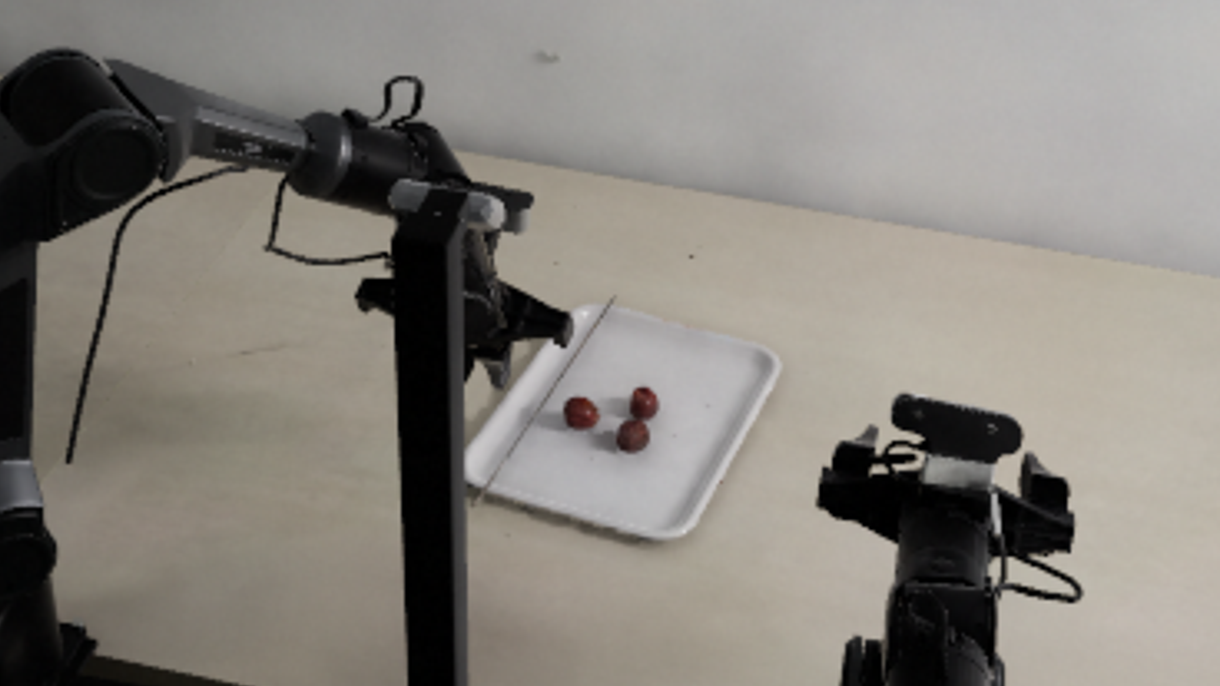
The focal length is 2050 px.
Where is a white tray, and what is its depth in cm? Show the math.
Pixel: (634, 352)
Opposite edges: (514, 387), (735, 452)
Size in pixels = √((735 - 514)² + (452 - 387)²) = 230 px
Physical size ≈ 19.4 cm
Distance = focal length · physical size / size in pixels = 2050 · 19.4 / 230 = 172.9 cm
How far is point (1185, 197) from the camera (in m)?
1.873
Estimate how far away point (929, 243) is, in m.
1.923
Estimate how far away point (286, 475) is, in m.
1.587
